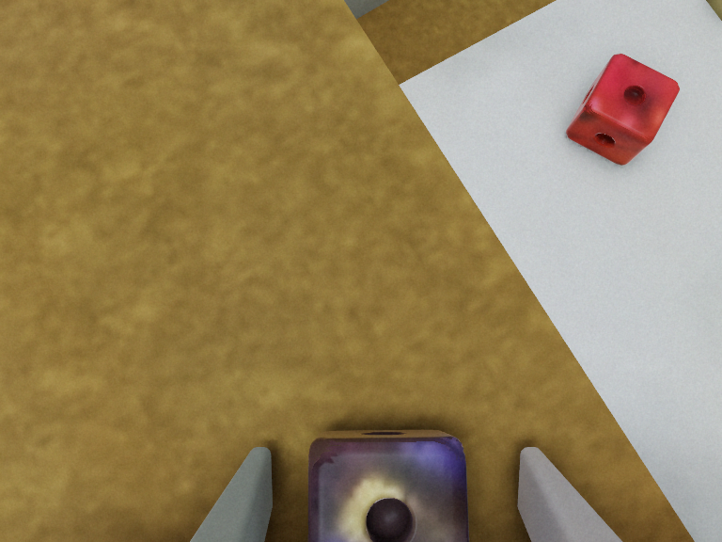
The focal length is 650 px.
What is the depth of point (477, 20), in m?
0.447
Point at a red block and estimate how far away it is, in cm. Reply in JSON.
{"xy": [637, 114], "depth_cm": 28.8}
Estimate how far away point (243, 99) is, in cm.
19.8
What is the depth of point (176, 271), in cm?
18.8
